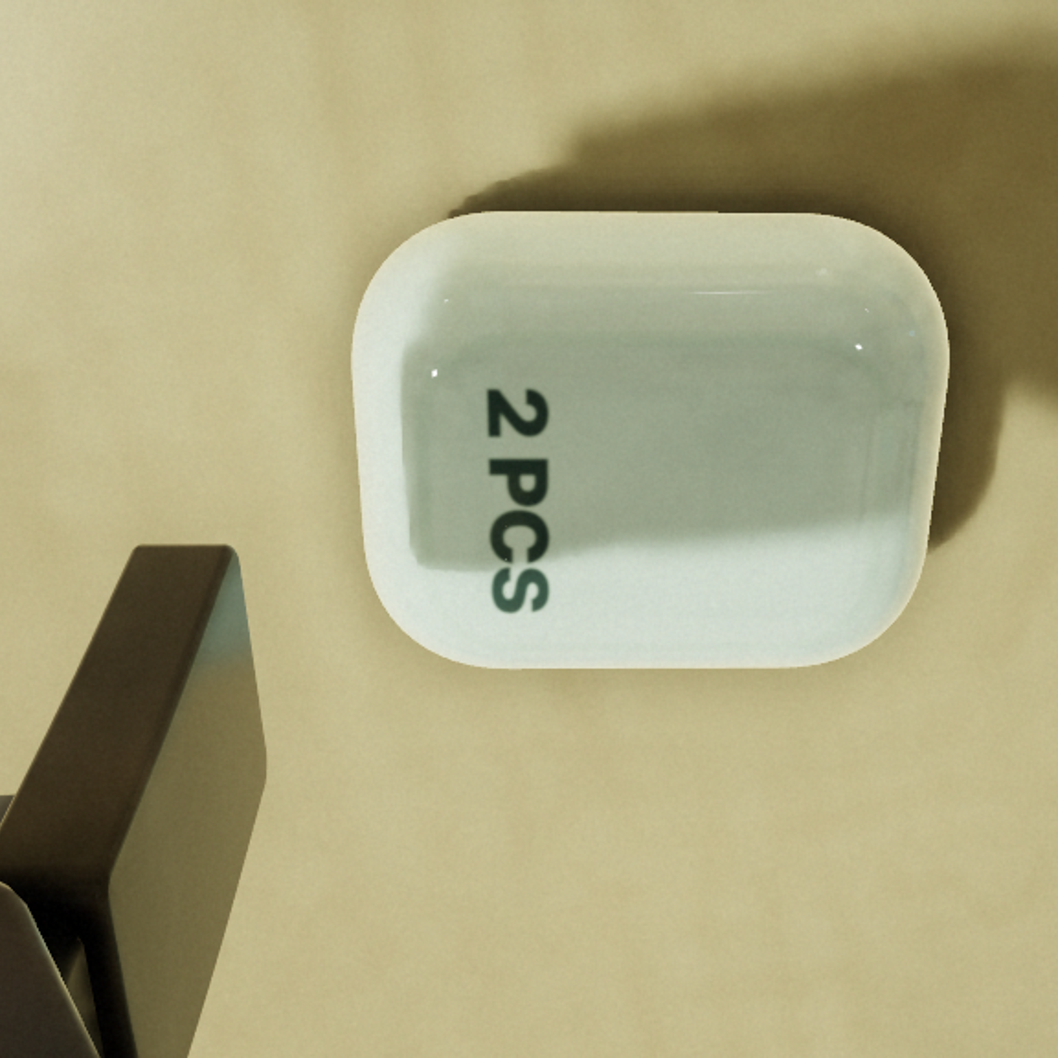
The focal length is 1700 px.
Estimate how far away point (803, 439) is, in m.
0.146
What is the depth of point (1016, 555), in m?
0.177
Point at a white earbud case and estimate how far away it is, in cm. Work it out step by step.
Position in the image: (561, 445)
Endpoints: (356, 439), (940, 439)
Size in the image = 940 - 356 = 584 px
True size: about 5.1 cm
Depth = focal length * true size / size in the image = 1700 * 5.1 / 584 = 14.8 cm
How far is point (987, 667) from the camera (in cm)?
18.5
